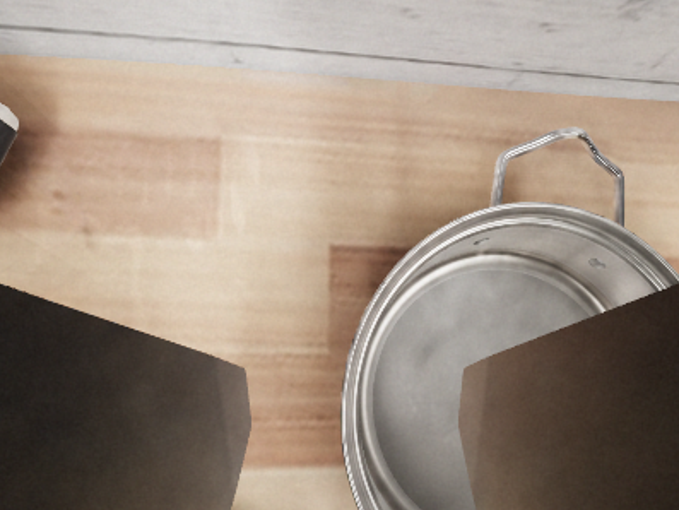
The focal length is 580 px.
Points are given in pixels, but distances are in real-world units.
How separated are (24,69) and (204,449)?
0.135 m

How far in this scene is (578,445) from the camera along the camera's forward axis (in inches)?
1.74

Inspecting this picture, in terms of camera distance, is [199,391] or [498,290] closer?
[199,391]

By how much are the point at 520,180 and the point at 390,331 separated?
0.061 meters

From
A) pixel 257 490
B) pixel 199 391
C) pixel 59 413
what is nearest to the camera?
pixel 59 413

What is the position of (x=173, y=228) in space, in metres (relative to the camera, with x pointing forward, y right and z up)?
(0.157, -0.044, 0.007)

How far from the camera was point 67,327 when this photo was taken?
0.127 feet

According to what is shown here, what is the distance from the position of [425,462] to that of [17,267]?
116 millimetres

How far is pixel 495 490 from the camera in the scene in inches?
2.70

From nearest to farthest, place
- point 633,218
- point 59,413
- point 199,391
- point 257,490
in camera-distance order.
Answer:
point 59,413 → point 199,391 → point 257,490 → point 633,218

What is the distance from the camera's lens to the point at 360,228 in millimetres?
163

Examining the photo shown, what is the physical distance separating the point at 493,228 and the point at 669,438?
11.2 cm

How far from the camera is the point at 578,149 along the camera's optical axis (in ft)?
0.577

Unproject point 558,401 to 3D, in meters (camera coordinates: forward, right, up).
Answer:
(0.048, 0.018, -0.012)

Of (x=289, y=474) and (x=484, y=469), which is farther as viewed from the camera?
(x=289, y=474)

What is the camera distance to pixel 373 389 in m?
0.154

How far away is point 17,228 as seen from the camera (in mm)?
152

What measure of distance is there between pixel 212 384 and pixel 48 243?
0.338 feet

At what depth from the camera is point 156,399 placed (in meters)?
0.054

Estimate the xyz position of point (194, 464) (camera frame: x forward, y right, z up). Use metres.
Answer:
(0.064, -0.016, -0.023)

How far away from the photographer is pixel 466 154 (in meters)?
0.171

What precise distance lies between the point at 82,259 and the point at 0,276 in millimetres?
20
